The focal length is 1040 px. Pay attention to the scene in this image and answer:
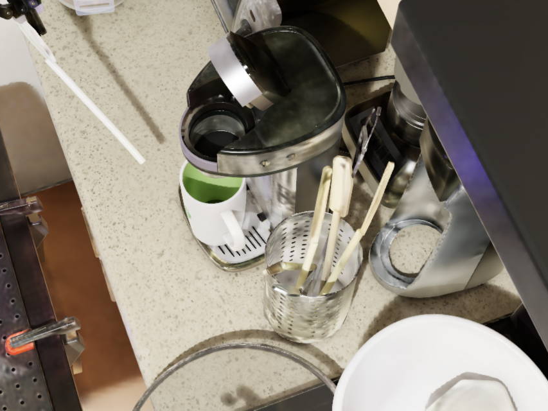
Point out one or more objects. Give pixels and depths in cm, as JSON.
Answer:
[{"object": "wooden spatula", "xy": [343, 183], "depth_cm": 125.9}, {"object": "metal utensil", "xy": [355, 165], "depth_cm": 123.3}, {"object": "black coffee machine", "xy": [248, 114], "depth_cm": 126.0}, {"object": "wooden spoon", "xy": [364, 228], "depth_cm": 127.1}]

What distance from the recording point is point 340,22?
4.801 feet

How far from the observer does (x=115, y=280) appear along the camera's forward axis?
1456 mm

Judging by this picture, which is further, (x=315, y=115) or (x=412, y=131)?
(x=412, y=131)

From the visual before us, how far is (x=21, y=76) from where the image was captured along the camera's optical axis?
2.03m

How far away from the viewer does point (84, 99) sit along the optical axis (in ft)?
4.46

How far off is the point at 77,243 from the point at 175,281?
1003mm

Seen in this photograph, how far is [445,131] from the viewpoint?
1.966 ft

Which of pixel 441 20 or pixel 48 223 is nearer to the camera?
pixel 441 20

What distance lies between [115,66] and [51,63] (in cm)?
25.8

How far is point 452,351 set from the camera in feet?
4.20

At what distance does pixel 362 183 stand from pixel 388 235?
9.7 cm

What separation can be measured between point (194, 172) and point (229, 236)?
9.9 centimetres

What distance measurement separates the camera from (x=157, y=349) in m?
1.42

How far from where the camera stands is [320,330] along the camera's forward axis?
1384 millimetres

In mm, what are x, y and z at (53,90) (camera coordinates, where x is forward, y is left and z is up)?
(1580, 334, 174)

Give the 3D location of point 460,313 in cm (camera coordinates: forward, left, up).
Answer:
(145.0, -25.9, -15.0)

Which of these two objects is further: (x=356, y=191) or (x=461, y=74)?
(x=356, y=191)
